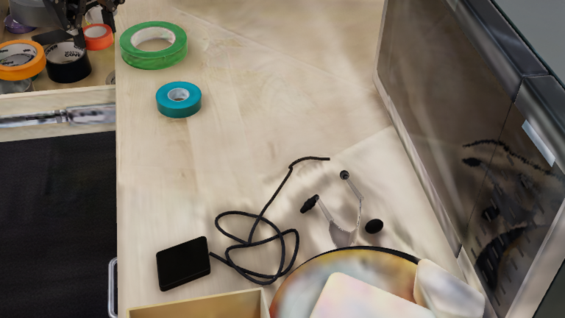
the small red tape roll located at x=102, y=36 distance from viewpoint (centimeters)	102
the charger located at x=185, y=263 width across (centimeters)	7
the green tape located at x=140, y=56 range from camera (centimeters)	107
